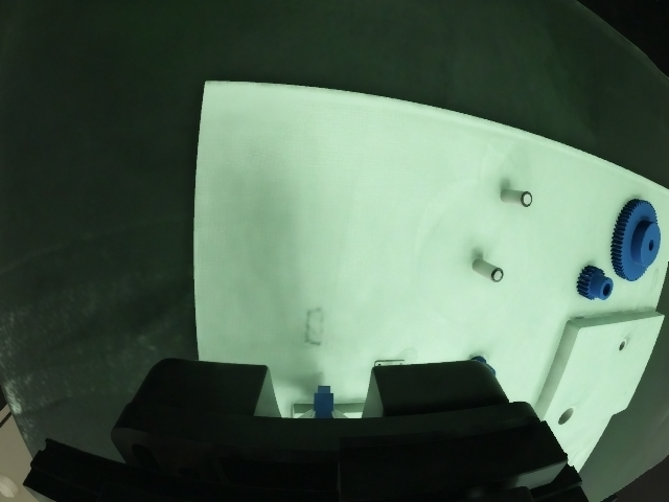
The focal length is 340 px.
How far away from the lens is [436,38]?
5.60 inches

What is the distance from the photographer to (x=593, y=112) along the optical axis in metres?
0.17

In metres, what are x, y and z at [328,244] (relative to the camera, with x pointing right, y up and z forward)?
(-0.003, 0.003, 0.153)

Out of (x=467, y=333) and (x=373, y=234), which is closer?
(x=373, y=234)

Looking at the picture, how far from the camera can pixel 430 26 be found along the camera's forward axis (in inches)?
5.52

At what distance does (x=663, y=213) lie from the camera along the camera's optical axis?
0.623 feet

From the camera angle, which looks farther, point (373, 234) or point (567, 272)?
point (567, 272)

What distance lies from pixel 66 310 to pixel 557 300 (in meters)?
0.30

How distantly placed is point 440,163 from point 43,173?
0.678ft

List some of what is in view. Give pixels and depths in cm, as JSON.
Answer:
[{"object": "small blue gear", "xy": [592, 279], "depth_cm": 17.4}, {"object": "large blue gear", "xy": [637, 222], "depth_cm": 17.2}]

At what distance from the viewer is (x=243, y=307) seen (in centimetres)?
15.4

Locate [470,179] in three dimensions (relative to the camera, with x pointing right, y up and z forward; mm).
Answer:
(68, 36, 156)

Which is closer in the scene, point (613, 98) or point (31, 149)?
point (31, 149)

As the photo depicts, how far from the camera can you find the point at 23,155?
0.399 feet

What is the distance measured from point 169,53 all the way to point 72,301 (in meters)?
0.14

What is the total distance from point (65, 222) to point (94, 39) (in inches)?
3.81

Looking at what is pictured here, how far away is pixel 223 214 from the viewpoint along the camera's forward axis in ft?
0.47

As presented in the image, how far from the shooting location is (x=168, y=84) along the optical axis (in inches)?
5.13
